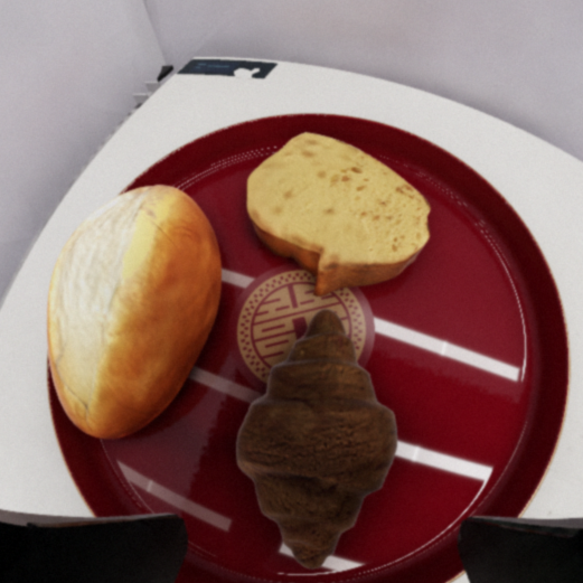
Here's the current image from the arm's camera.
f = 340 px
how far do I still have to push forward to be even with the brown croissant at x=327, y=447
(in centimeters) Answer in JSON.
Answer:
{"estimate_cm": 3.4}
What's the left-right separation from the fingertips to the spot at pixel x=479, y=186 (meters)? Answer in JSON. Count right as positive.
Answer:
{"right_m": 0.104}
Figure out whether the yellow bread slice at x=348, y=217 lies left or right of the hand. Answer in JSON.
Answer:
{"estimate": "right"}
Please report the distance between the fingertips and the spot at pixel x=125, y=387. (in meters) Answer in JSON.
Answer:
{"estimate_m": 0.102}
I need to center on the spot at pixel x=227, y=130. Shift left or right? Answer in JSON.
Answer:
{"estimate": "left"}
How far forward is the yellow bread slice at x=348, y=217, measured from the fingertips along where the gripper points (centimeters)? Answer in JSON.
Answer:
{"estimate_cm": 12.2}
